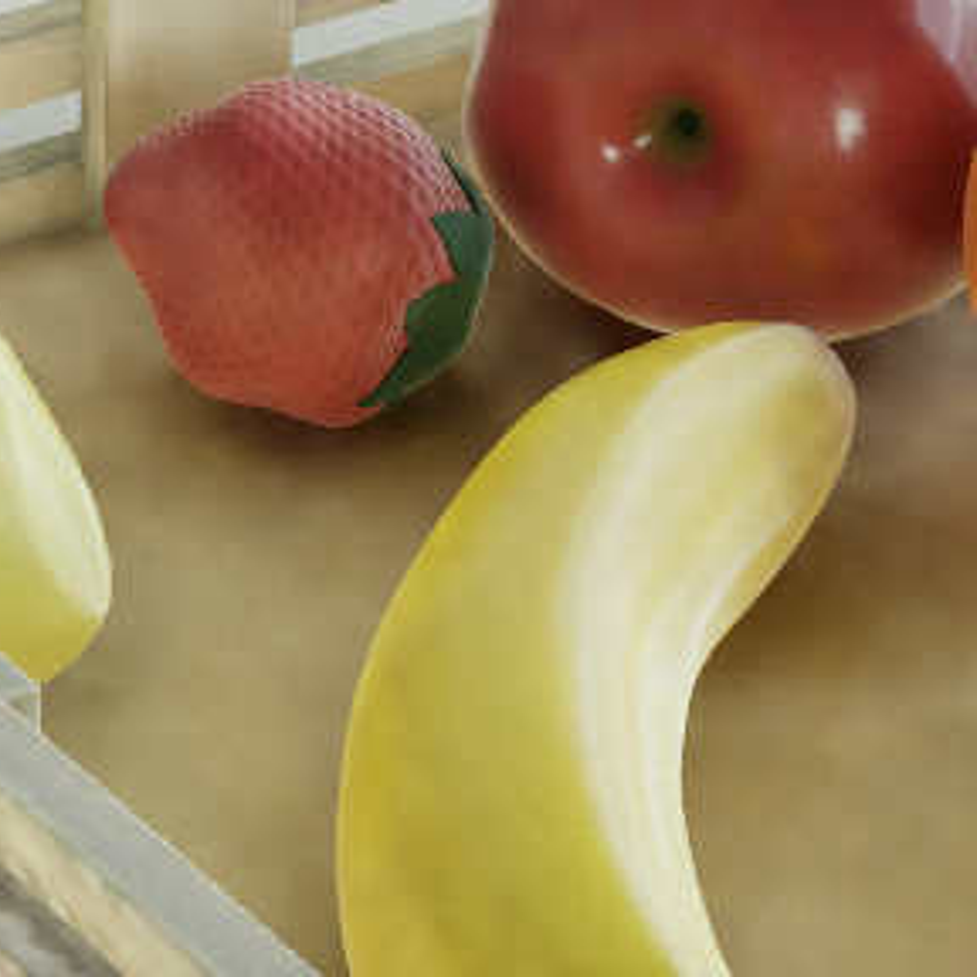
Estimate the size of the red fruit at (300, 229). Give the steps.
Physical span ≈ 4.4 cm
Edges: (232, 91), (389, 406)
Span in pixels = √((389 - 232)² + (406 - 91)²) = 352 px
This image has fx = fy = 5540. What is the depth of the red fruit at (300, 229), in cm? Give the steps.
Depth = focal length × physical span / span in pixels = 5540 × 4.4 / 352 = 69.3 cm
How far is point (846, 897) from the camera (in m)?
0.616
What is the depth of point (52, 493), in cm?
63.8
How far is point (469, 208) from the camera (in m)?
0.694
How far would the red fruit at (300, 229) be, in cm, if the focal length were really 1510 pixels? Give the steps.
Depth = focal length × physical span / span in pixels = 1510 × 4.4 / 352 = 18.9 cm
